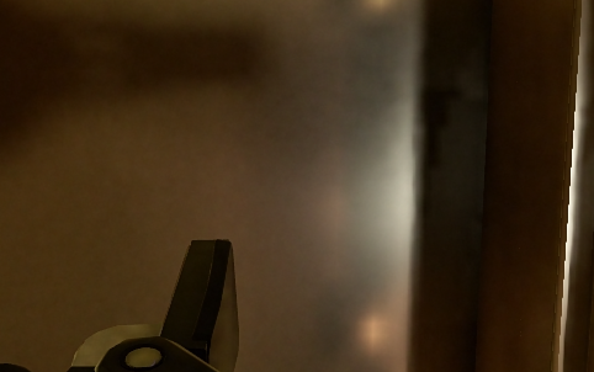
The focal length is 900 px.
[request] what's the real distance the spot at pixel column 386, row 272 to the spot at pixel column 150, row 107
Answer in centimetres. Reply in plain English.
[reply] As the crow flies, the spot at pixel column 386, row 272 to the spot at pixel column 150, row 107 is 12.2 centimetres.
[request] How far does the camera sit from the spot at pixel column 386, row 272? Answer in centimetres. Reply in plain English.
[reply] The estimated depth of the spot at pixel column 386, row 272 from the camera is 38.7 centimetres.
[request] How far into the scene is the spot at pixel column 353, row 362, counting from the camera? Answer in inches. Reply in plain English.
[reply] Seen from the camera, the spot at pixel column 353, row 362 lies at a depth of 15.5 inches.
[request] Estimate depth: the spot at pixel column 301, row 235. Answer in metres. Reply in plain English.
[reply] The range from the camera to the spot at pixel column 301, row 235 is 0.381 metres.
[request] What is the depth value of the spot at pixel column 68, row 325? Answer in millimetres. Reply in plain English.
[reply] The distance between the lens and the spot at pixel column 68, row 325 is 381 millimetres.
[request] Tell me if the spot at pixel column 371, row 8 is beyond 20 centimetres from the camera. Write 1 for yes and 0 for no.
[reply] 1
